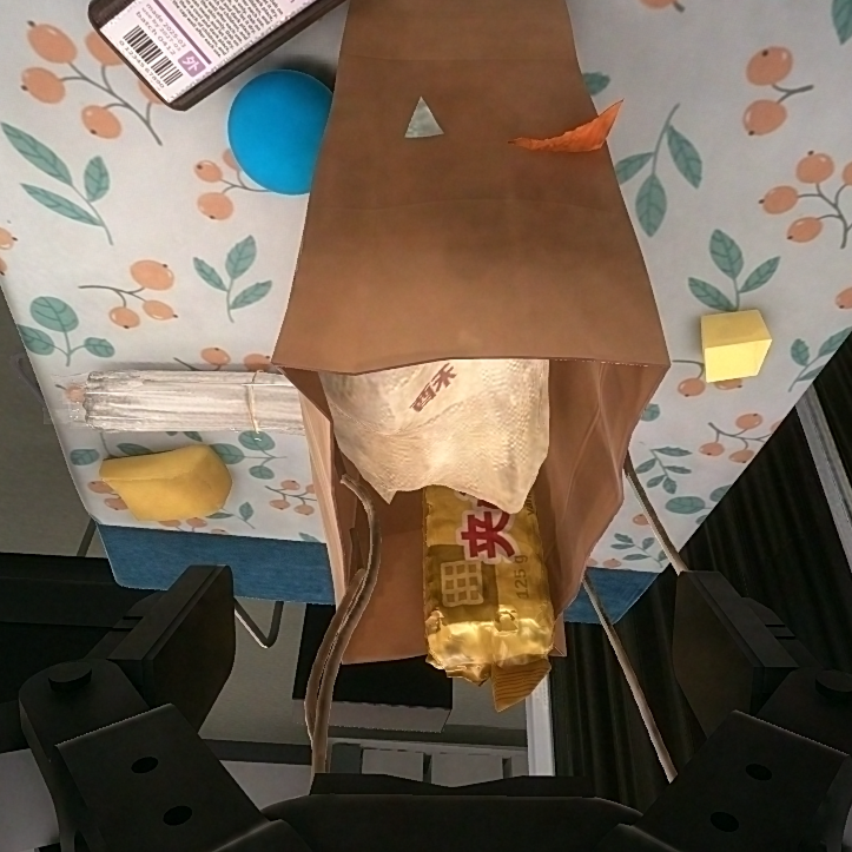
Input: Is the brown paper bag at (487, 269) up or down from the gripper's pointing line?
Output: up
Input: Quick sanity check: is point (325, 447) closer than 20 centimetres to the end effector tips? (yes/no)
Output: yes
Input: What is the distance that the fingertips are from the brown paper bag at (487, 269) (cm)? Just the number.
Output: 10.3
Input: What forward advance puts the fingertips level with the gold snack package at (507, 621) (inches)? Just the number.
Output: 5.7
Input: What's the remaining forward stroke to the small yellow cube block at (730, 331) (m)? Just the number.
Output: 0.373
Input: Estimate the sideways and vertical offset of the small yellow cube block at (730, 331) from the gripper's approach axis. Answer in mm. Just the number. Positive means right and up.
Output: 186, 20
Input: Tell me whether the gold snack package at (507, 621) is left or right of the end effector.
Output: right
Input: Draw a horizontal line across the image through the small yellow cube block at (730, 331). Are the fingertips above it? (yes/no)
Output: no
